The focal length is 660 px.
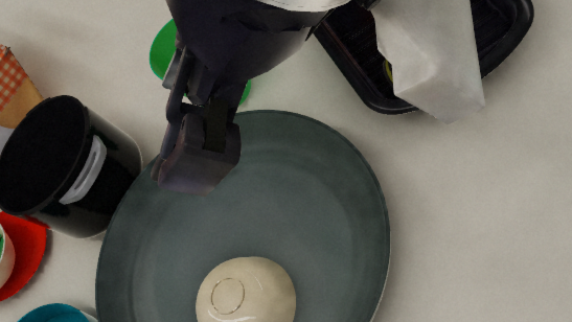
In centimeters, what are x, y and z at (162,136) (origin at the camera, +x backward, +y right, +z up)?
(-64.2, -12.1, 2.4)

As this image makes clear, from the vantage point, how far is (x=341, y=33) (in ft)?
2.000

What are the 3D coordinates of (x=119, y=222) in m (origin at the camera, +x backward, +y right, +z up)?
(-0.574, -0.145, -0.053)

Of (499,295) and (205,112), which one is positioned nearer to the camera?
(205,112)

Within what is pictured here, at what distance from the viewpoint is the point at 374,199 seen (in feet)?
1.657

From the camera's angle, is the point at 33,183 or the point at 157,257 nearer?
the point at 157,257

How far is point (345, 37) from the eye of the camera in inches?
23.73

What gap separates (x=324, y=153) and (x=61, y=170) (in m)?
0.273

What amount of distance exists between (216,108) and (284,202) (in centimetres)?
24.6

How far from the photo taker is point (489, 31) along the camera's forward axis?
54.9 cm

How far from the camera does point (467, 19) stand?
0.997ft

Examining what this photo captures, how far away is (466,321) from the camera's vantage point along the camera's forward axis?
457 mm

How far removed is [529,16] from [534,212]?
155 mm

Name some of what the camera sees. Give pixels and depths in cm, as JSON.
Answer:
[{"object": "small cream bowl", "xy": [253, 321], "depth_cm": 47.8}, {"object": "black pot", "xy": [58, 150], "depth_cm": 63.9}]

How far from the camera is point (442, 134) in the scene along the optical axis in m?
0.527

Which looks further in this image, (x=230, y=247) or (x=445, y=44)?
(x=230, y=247)

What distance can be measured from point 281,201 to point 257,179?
0.109 feet

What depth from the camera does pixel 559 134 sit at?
0.491m
